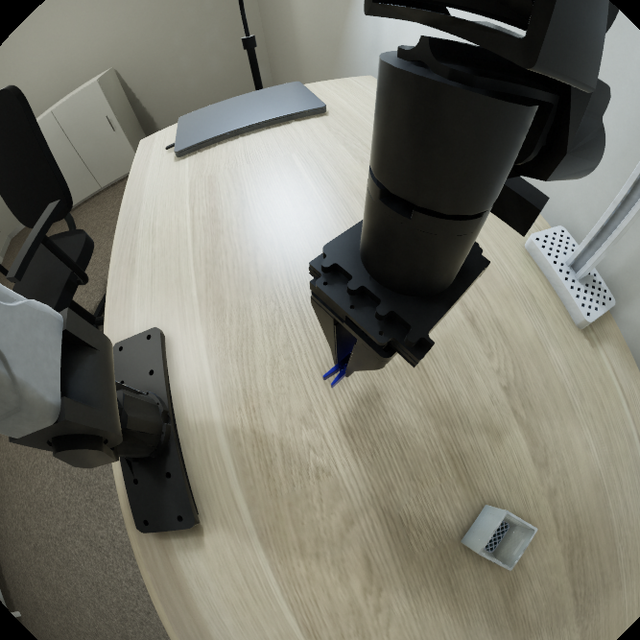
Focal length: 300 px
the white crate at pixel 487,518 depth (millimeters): 168
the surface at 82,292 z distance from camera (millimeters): 1311
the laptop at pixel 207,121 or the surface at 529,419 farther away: laptop at pixel 207,121
